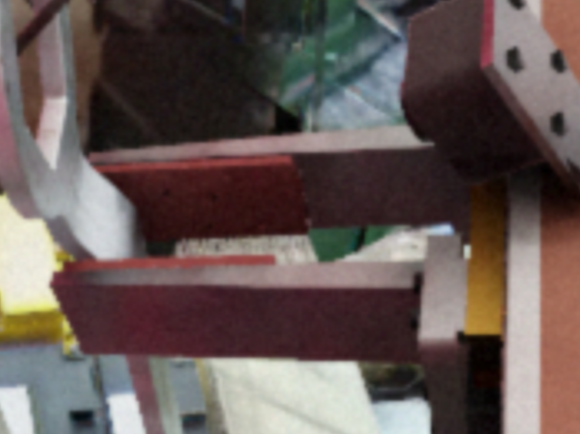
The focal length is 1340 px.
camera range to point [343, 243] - 73.2 in.
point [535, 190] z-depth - 9.3 in.
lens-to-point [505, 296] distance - 8.7 in.
